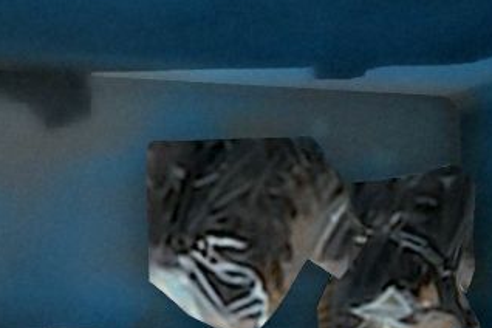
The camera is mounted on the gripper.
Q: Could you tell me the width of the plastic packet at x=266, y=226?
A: 3.0 inches
